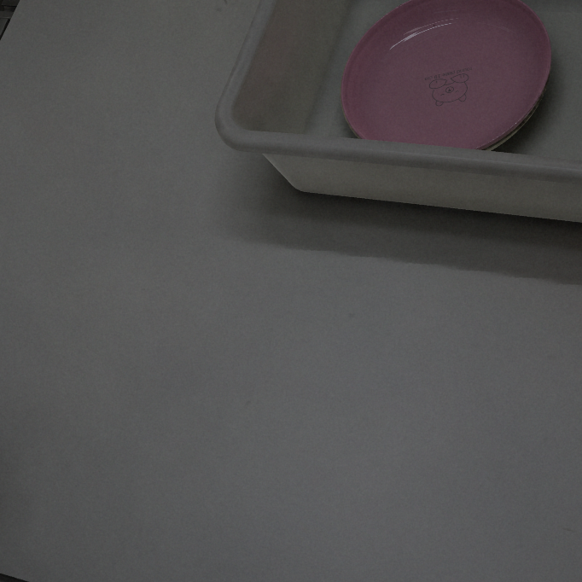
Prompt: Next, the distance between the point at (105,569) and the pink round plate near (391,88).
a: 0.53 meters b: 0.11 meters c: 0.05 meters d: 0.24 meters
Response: a

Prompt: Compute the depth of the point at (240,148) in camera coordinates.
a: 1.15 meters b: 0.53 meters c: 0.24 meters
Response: a

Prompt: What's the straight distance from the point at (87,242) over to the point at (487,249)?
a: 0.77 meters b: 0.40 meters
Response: b

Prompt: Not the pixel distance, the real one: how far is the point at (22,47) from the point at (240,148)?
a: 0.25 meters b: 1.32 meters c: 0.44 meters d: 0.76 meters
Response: c

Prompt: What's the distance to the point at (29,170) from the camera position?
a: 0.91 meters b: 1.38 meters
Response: b

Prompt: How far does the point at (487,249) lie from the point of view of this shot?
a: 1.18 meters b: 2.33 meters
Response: a

